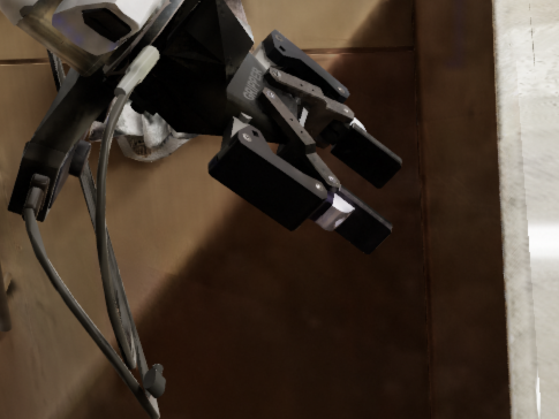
How much distance separates the camera from the spot at pixel (478, 17)? (in m) Roughly is fine. Answer in a sentence. The distance between the lens and the spot at pixel (478, 17) is 1.4 m.
From the camera, how far is the spot at pixel (443, 88)? (in m) Roughly is fine. Use a full sentence. The distance between the camera and the spot at pixel (443, 88) comes out to 1.5 m.
For this image, determine the depth of the spot at pixel (451, 219). (in m) Roughly is fine. Answer in a sentence. From the lens, the spot at pixel (451, 219) is about 1.5 m away.
How far apart, point to point, are the spot at pixel (481, 401) and the spot at pixel (445, 8)? (in m) Roughly is fine. Reply in plain English. Straight-line distance, the spot at pixel (481, 401) to the spot at pixel (445, 8): 0.4 m.
Camera distance of the spot at pixel (445, 8)? (in m) Roughly is fine. Answer in a sentence. The spot at pixel (445, 8) has a depth from the camera of 1.4 m.
Measure the spot at pixel (451, 219) to the spot at pixel (263, 75), straight line. (in m) Roughly is fine. Answer in a sentence. Taking depth into account, the spot at pixel (451, 219) and the spot at pixel (263, 75) are 0.6 m apart.
Please determine whether the spot at pixel (481, 401) is closer to the camera than the spot at pixel (263, 75). no
